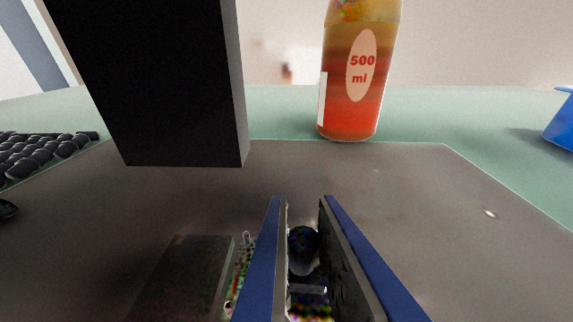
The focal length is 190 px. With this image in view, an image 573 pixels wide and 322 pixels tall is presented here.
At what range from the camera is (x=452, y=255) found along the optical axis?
104mm

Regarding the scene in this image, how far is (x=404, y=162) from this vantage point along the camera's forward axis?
18.5 centimetres

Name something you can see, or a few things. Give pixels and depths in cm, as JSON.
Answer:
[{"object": "drink bottle", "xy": [351, 77], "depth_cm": 18.4}]

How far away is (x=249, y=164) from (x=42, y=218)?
142 millimetres

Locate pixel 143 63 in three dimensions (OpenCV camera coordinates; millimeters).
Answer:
(-100, -68, 134)

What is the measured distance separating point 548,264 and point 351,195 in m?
0.103

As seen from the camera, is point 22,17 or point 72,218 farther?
point 22,17

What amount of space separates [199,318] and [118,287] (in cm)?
4.8

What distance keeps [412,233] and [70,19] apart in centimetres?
25.4

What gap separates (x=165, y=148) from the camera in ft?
0.554

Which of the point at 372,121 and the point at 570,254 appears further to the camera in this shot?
the point at 372,121

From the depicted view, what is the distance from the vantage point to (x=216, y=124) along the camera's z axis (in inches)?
6.13

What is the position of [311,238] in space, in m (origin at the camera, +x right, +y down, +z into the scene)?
(0.010, 0.030, 0.074)

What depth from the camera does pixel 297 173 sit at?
0.554ft

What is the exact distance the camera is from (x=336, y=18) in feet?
0.569

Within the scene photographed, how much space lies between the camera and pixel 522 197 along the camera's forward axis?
0.143 metres

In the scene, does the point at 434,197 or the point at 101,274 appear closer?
the point at 101,274

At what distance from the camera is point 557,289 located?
0.090 metres
